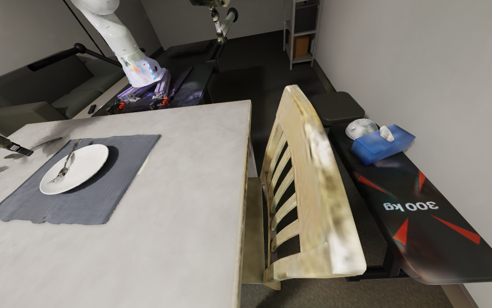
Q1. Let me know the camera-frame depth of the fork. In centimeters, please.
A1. 52.4 centimetres

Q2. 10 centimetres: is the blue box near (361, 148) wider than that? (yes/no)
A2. Yes

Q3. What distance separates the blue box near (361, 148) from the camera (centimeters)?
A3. 75.8 centimetres

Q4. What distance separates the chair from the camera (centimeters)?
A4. 19.9 centimetres

